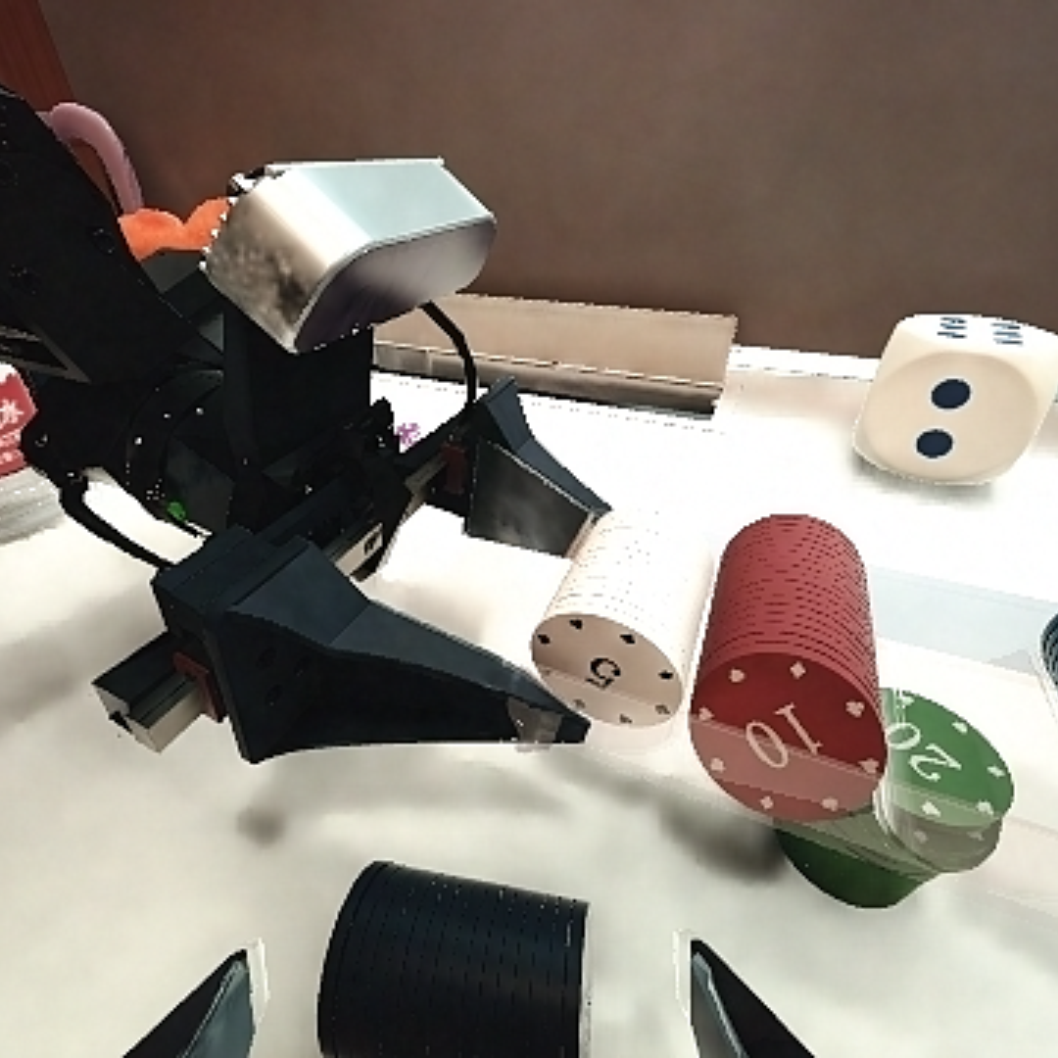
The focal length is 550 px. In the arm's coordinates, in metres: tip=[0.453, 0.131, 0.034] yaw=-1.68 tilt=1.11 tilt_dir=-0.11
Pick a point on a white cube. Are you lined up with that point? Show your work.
White cube: pixel (968, 389)
Where the gripper would land if it went straight down: (485, 1045)
Error right in the picture ~ 0.263 m
Error up in the picture ~ 0.254 m
Picture right, in the arm's axes = (cos(yaw), sin(yaw)) = (cos(-1.68), sin(-1.68)) = (-0.109, -0.994)
Picture up, in the arm's axes = (-sin(yaw), cos(yaw)) = (0.994, -0.109)
Move = error right * picture right + error up * picture up = 0.263 * (-0.109, -0.994) + 0.254 * (0.994, -0.109) = (0.224, -0.289) m
Target = tip + move = (0.453, 0.131) + (0.224, -0.289) = (0.677, -0.158) m
Distance to move = sqrt(0.224**2 + (-0.289)**2) = 0.366 m
Lined up (within 0.02 m)? 0.366 >= 0.02, so no
